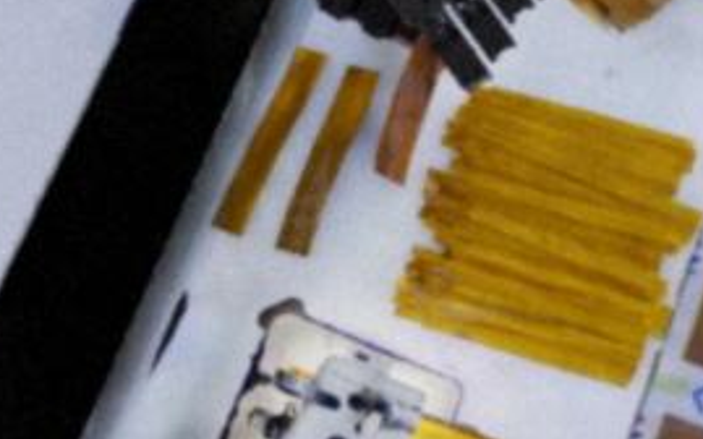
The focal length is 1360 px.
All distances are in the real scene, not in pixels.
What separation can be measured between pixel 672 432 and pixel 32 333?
41.49 inches

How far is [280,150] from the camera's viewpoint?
1293 mm

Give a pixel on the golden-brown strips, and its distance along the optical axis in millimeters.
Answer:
(463, 307), 1278 millimeters

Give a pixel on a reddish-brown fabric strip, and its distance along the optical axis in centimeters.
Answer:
(393, 155), 125.1 centimeters

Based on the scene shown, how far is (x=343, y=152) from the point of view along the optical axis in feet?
4.24

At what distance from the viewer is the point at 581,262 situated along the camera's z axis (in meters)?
1.29

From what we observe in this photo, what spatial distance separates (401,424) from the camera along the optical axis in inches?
40.42

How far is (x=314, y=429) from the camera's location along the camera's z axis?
102.3 cm

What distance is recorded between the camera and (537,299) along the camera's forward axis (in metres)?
1.28

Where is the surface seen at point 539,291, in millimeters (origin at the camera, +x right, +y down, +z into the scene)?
(174, 67, 1285)

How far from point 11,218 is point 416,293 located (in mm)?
556

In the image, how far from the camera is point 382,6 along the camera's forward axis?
3.794 feet

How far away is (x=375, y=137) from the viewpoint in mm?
1309

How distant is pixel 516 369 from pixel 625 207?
0.18 metres

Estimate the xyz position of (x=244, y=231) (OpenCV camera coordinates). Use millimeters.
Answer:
(-101, 11, 1285)
